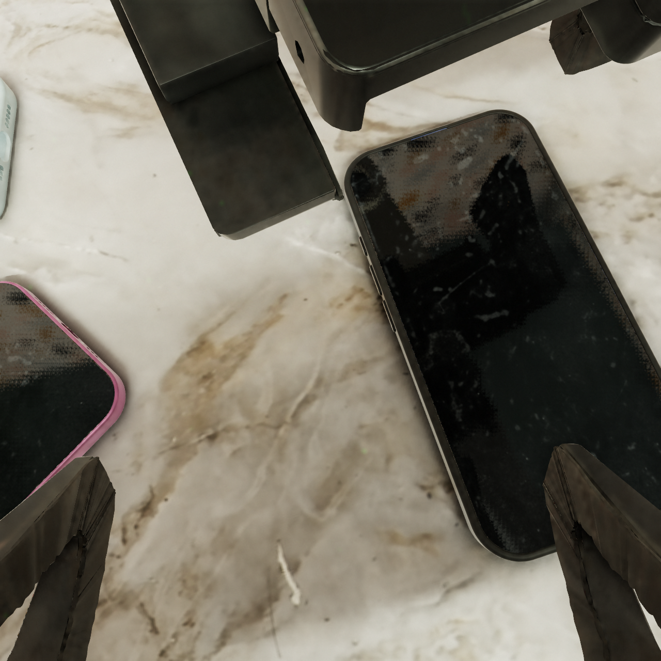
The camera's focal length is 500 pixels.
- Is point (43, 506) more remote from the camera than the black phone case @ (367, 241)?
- no
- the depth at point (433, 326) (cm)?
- 16.9 centimetres
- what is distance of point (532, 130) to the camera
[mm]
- 185 millimetres
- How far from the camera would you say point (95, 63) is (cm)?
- 22.1 centimetres
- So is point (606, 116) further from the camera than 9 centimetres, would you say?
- yes
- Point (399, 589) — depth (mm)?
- 156 millimetres
